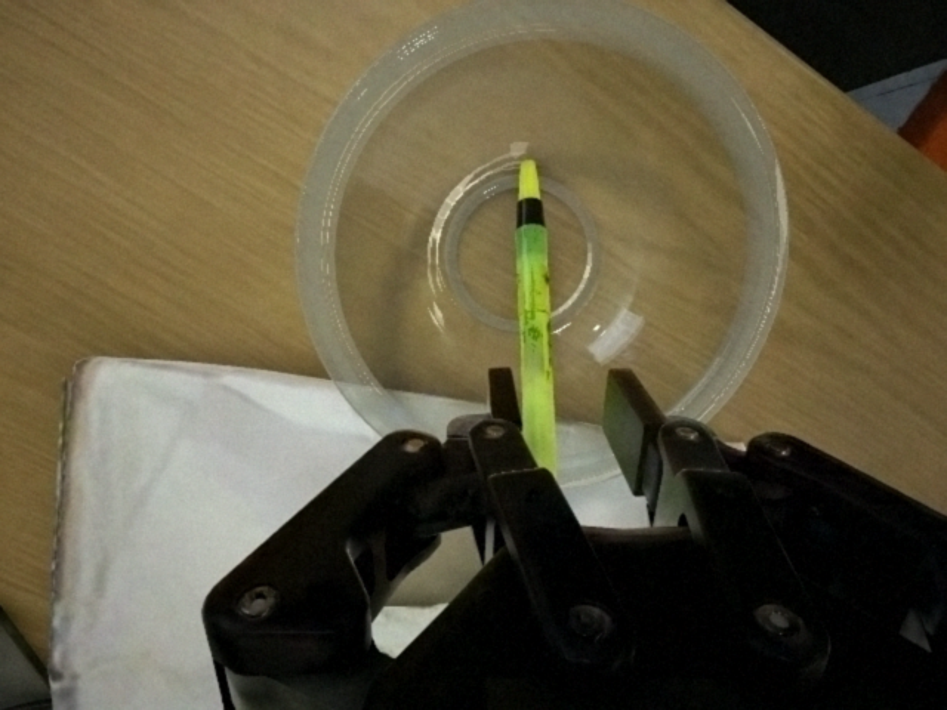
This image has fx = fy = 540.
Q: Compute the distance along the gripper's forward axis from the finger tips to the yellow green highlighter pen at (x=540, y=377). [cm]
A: 3.8 cm
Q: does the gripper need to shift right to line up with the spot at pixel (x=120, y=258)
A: no
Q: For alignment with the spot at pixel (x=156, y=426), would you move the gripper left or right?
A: left
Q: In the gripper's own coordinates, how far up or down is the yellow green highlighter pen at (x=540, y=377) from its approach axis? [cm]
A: down by 1.2 cm
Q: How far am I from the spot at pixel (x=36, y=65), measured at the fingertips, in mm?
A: 276 mm
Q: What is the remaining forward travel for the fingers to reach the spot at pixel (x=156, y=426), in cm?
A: 6.1 cm
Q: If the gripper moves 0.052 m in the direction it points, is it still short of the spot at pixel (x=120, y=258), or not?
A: yes
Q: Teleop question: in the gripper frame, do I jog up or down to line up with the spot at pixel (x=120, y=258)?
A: up
